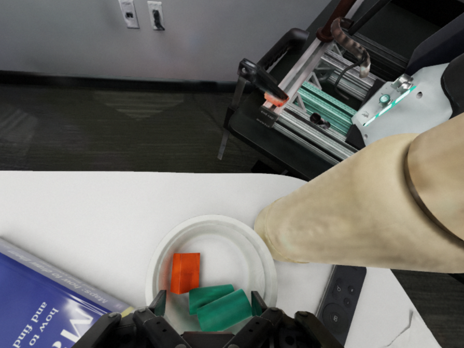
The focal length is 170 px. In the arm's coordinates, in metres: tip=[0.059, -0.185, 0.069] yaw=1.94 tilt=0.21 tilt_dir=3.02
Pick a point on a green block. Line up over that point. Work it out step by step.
Green block: at (219, 316)
Going straight down, the gripper lands at: (204, 284)
Gap right in the picture ≈ 0.013 m
Gap up in the picture ≈ -0.023 m
Picture right, in the arm's axes = (cos(yaw), sin(yaw)) = (cos(1.94), sin(1.94)) = (-0.361, 0.933)
Picture up, in the arm's axes = (-sin(yaw), cos(yaw)) = (-0.933, -0.361)
Move = gap right * picture right + gap up * picture up = 0.013 * (-0.361, 0.933) + (-0.023) * (-0.933, -0.361) = (0.017, 0.020) m
New position = tip + move = (0.059, -0.185) + (0.017, 0.020) = (0.076, -0.165) m
Distance to move = sqrt(0.017^2 + 0.020^2) = 0.026 m
Lined up to begin with (within 0.02 m)? 0.026 >= 0.02, so no
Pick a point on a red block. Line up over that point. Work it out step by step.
Red block: at (185, 283)
Going straight down, the gripper lands at: (204, 284)
Gap right in the picture ≈ -0.026 m
Gap up in the picture ≈ 0.005 m
Picture right, in the arm's axes = (cos(yaw), sin(yaw)) = (cos(1.94), sin(1.94)) = (-0.361, 0.933)
Picture up, in the arm's axes = (-sin(yaw), cos(yaw)) = (-0.933, -0.361)
Move = gap right * picture right + gap up * picture up = -0.026 * (-0.361, 0.933) + 0.005 * (-0.933, -0.361) = (0.005, -0.026) m
New position = tip + move = (0.059, -0.185) + (0.005, -0.026) = (0.064, -0.211) m
Distance to move = sqrt(0.005^2 + (-0.026)^2) = 0.026 m
Lined up to begin with (within 0.02 m)? 0.026 >= 0.02, so no
